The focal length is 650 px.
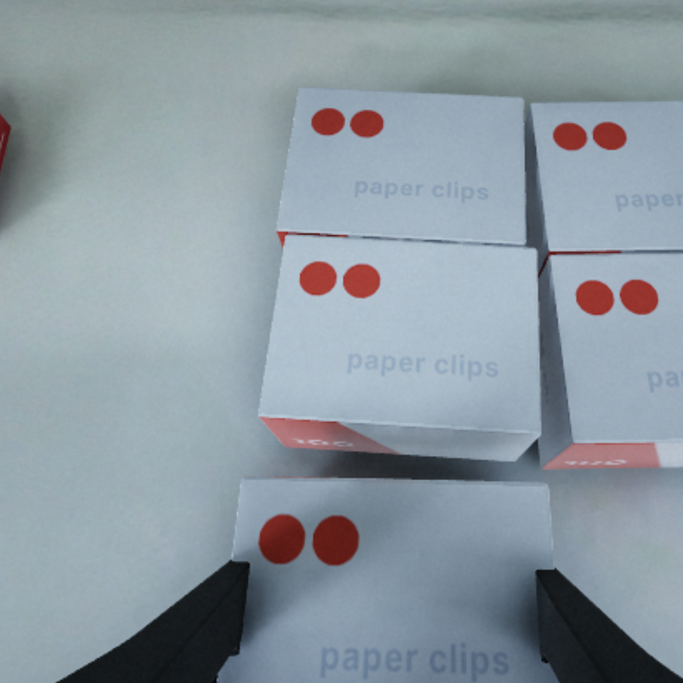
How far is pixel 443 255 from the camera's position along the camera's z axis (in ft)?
0.41

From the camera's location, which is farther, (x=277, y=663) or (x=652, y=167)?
(x=652, y=167)

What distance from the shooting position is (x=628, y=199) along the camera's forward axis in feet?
0.41

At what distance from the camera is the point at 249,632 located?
102 mm

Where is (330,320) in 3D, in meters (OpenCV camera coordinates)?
(-0.002, -0.004, 0.123)

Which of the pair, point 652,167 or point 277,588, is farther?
point 652,167

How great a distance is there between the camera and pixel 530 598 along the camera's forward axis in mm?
99

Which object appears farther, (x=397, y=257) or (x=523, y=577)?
(x=397, y=257)

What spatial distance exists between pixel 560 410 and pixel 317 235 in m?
0.06

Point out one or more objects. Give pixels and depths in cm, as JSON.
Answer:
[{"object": "white box", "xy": [420, 563], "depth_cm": 10.2}]

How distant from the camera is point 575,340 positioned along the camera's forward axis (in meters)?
0.12

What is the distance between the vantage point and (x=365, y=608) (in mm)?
101

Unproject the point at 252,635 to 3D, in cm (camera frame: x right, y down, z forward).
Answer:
(-1.3, 4.4, 10.1)

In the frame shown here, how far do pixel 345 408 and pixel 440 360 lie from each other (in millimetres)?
19

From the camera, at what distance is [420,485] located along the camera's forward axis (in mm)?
106

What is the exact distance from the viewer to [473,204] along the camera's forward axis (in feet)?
0.42

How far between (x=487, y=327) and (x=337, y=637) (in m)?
0.06
